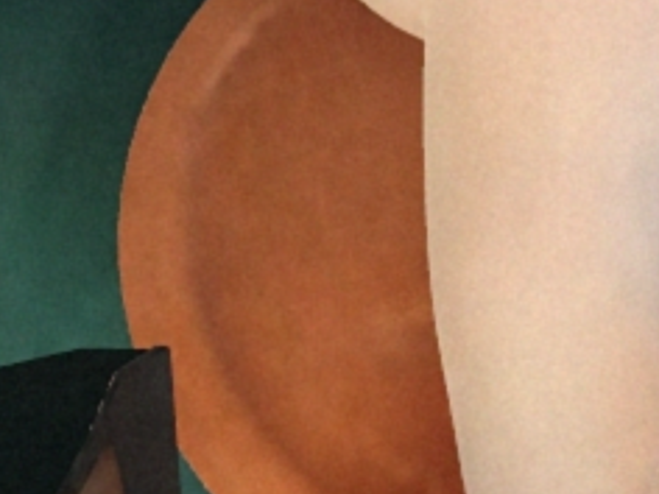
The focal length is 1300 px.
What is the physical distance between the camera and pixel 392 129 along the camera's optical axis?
0.374 ft

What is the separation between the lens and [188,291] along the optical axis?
10.7 centimetres

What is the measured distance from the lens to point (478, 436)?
0.253 ft

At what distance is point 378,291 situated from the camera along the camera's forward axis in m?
0.106

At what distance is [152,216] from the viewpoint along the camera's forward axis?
0.111m

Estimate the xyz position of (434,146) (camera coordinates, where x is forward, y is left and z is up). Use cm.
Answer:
(8.6, -0.7, 0.7)

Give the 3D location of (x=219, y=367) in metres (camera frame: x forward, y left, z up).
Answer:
(0.104, 0.008, -0.009)

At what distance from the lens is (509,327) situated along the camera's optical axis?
0.243ft

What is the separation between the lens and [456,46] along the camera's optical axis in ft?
0.281

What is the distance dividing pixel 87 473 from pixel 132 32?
0.096 metres

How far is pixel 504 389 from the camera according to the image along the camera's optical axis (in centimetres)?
7.4

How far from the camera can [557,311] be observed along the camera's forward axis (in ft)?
0.236

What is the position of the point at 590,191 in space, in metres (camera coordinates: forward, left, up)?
(0.074, -0.015, 0.003)
